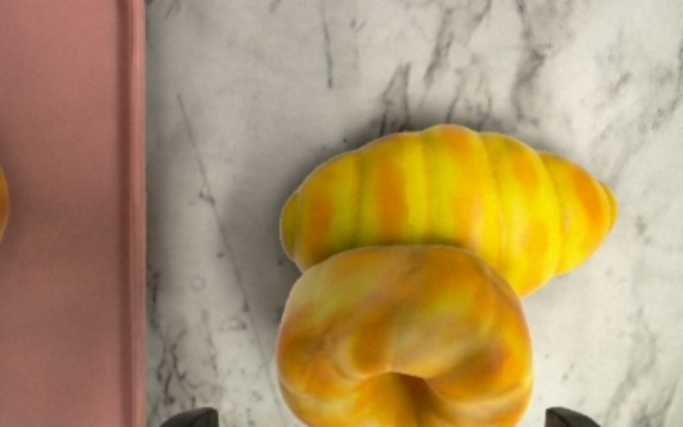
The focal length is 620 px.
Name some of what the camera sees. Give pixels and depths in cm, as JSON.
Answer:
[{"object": "pumpkin shaped bread", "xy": [447, 364], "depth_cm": 19.9}]

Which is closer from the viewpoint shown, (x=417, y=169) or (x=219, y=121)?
(x=417, y=169)

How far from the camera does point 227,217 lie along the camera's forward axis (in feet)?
0.822

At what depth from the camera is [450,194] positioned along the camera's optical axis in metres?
0.215

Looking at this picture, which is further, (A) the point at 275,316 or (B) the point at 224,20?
(A) the point at 275,316

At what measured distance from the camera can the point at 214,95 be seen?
23.8 cm

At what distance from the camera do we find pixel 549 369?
27.2 centimetres

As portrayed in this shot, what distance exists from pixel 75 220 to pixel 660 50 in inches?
9.41

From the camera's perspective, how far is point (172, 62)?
235 millimetres

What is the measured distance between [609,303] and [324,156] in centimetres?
13.8

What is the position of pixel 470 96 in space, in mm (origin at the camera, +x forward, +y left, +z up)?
(241, -52, 46)

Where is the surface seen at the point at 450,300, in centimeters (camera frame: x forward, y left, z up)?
(19.4, -3.4, -2.7)

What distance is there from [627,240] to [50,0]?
0.799ft

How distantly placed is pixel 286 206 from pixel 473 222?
0.072 meters

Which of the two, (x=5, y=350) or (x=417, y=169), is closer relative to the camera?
(x=417, y=169)

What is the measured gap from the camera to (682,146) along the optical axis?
248mm

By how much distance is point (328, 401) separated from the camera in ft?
0.696

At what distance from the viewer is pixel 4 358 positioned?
10.19 inches
